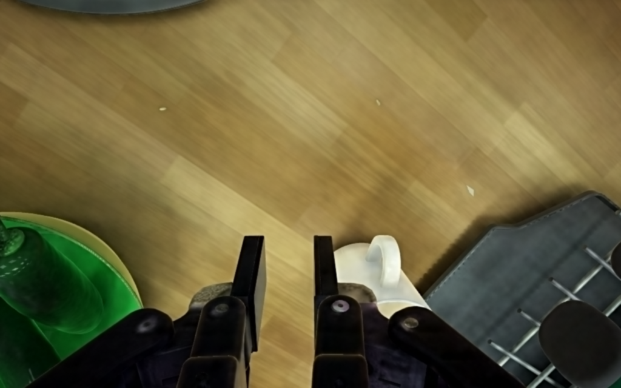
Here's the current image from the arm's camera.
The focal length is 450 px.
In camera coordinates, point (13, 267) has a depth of 21.4 centimeters.
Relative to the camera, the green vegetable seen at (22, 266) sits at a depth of 21.6 centimeters.
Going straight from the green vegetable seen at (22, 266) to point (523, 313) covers 30.7 centimeters.
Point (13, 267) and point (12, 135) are 10.4 centimeters apart.
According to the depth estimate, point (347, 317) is 11.7 centimeters from the camera.
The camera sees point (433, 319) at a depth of 11.6 centimeters.
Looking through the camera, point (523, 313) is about 31.0 centimeters away.
